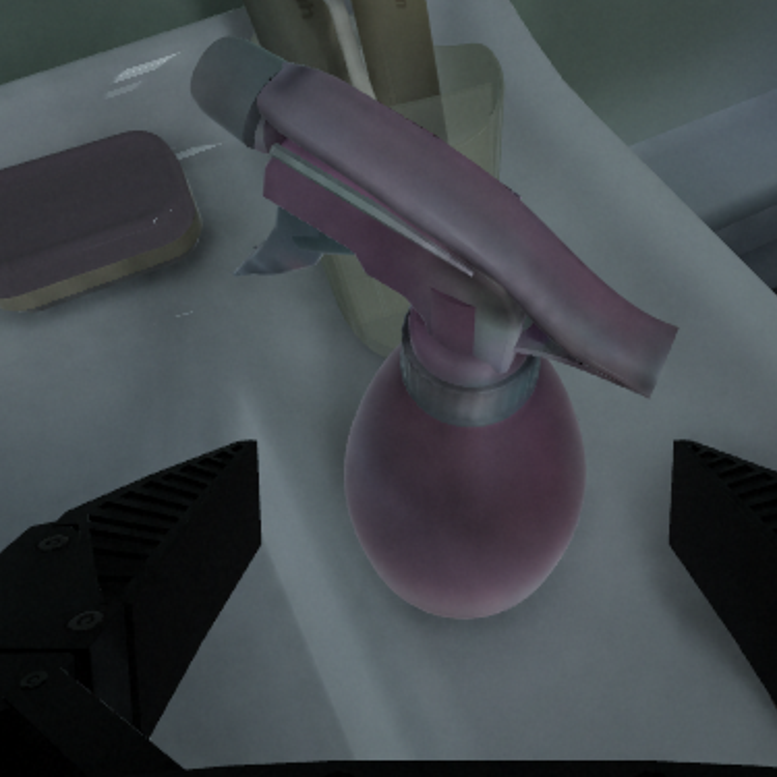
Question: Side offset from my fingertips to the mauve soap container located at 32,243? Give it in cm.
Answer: 19.0 centimetres to the left.

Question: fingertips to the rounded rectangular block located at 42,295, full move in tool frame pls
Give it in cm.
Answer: 18.9 centimetres to the left, then 2.8 centimetres up, then 12.2 centimetres forward.

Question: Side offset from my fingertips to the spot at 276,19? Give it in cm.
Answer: 7.4 centimetres to the left.

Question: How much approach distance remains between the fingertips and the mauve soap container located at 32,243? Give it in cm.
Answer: 11.9 centimetres.

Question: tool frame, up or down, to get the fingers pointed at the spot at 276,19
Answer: Up.

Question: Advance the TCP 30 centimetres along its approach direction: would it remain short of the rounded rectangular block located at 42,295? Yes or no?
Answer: No.

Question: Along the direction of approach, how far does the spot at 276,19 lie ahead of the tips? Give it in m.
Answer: 0.105 metres.

